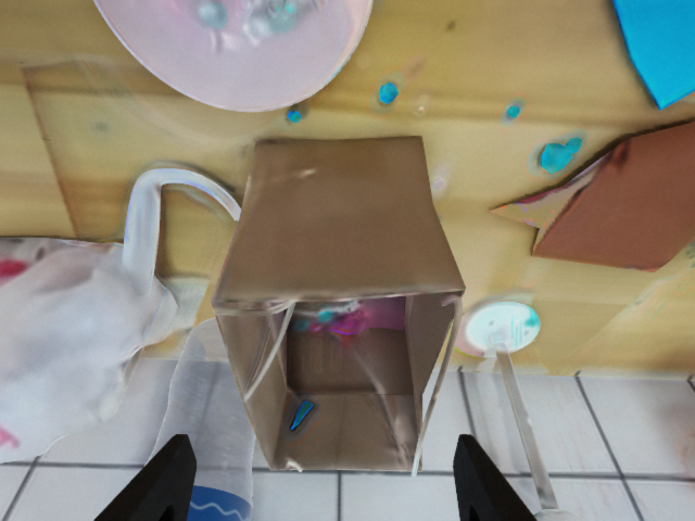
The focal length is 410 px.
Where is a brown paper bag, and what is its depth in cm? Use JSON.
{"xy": [341, 248], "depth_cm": 14.9}
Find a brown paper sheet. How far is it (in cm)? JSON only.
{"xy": [628, 225], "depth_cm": 23.7}
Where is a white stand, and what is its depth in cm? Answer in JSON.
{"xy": [491, 339], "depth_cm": 30.1}
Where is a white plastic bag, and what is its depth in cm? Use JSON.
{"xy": [64, 364], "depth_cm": 20.9}
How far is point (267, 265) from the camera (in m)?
0.14
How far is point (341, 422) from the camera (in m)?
0.25
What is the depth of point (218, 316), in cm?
13.8
